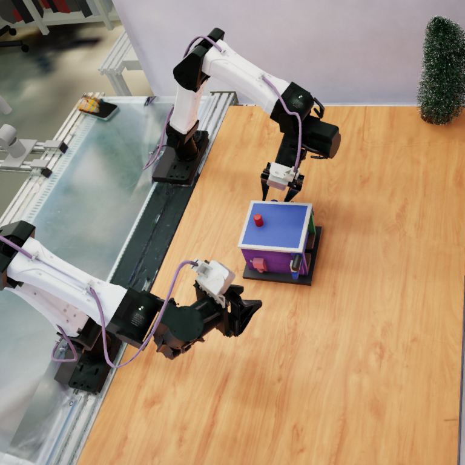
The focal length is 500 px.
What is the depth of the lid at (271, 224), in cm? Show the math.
Actual size ≈ 14.8 cm
Edge pixels: (245, 218), (306, 233)
Size in pixels = √((306 - 245)² + (233 - 218)²) = 63 px
Depth = focal length · actual size / size in pixels = 500 · 14.8 / 63 = 117.5 cm
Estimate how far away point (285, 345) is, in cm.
105.7
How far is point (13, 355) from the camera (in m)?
1.210
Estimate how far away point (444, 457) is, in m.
0.864
